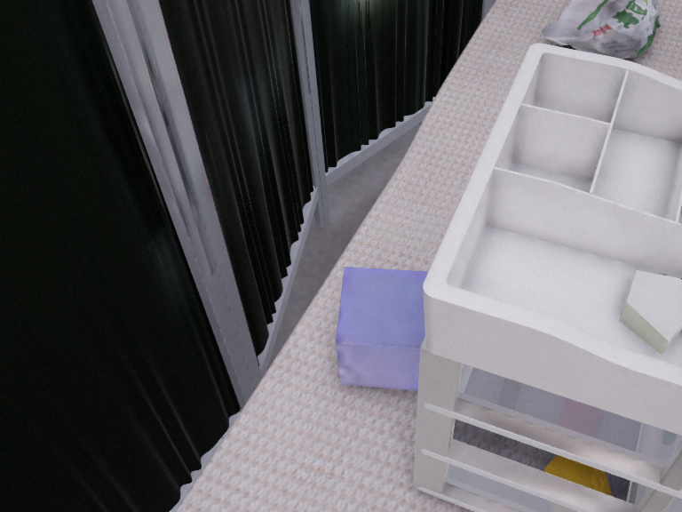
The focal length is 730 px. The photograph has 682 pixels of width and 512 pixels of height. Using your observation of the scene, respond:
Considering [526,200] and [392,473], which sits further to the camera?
[392,473]

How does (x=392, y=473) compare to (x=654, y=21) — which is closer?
(x=392, y=473)

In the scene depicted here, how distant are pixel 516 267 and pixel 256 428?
0.853ft

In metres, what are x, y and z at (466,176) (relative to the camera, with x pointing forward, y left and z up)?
(0.729, -0.125, 0.079)

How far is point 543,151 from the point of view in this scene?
44.7 cm

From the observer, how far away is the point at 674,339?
14.76 inches

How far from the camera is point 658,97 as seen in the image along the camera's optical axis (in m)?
0.45

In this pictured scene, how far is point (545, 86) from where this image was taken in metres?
0.47

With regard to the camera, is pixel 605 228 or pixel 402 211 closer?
pixel 605 228

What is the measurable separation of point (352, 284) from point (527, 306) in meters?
0.20

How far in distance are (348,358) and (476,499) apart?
0.14 meters

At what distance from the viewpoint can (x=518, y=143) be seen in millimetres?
450

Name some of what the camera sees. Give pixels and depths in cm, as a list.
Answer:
- white block (646, 292): 37.5 cm

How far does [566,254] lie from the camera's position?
41.4 cm

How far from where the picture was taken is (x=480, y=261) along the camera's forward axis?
0.41 metres

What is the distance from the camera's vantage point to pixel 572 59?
0.45 m

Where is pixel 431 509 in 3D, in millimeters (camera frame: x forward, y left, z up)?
(519, -64, -180)

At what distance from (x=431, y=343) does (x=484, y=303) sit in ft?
0.16
